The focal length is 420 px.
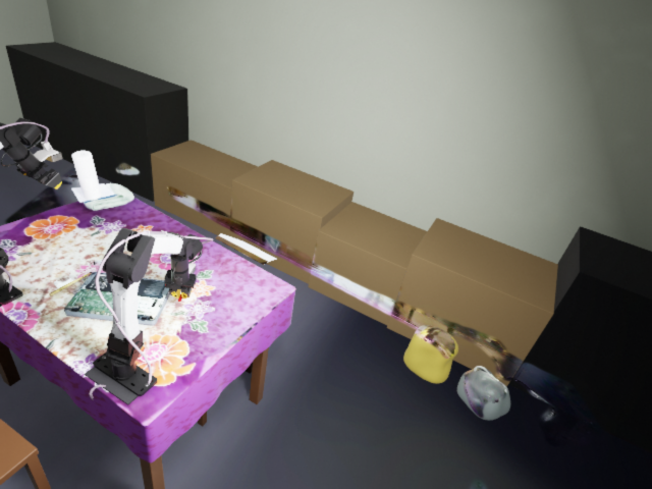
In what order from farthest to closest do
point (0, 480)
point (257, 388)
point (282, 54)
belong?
point (282, 54)
point (257, 388)
point (0, 480)

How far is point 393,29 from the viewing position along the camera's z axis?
7.976ft

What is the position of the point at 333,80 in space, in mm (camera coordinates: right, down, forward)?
(50, -1065, 2741)

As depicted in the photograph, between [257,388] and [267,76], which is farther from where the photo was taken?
[267,76]

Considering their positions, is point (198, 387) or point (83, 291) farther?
point (83, 291)

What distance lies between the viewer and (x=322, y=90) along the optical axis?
2.806 m

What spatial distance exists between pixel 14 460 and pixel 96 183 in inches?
44.61

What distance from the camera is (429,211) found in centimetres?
283.0

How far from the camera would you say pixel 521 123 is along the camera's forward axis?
2338 millimetres

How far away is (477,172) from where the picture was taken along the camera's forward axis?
2.568 m

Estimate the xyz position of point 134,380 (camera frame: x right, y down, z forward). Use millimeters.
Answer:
(-566, 403, 1248)

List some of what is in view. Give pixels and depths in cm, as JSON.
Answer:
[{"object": "folded pale green towel", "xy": [126, 196], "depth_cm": 203.3}, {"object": "white paper roll", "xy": [80, 159], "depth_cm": 181.3}]

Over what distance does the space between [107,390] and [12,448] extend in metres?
0.426

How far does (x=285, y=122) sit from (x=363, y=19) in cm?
88.2

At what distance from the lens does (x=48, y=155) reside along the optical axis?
4.796 ft

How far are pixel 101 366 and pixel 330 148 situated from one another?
2121mm

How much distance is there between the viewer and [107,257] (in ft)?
3.520

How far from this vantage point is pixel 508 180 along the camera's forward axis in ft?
8.211
